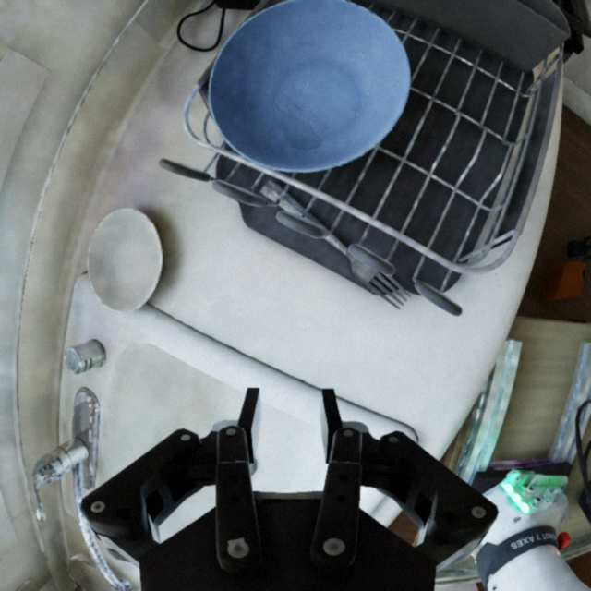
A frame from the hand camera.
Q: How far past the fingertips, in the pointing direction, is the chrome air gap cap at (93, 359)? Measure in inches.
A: Around 7.8 in forward.
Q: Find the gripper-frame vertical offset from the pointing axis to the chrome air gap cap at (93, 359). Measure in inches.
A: It's 3.1 in down.
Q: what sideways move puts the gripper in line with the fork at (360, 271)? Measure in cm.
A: Approximately 7.1 cm to the right.
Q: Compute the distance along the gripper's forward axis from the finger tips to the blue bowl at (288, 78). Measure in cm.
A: Roughly 15.2 cm ahead of the tips.
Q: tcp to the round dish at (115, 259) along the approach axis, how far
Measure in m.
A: 0.243 m forward.
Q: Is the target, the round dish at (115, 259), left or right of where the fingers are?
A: It's left for the round dish at (115, 259).
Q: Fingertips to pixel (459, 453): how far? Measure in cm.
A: It measures 41.5 cm.
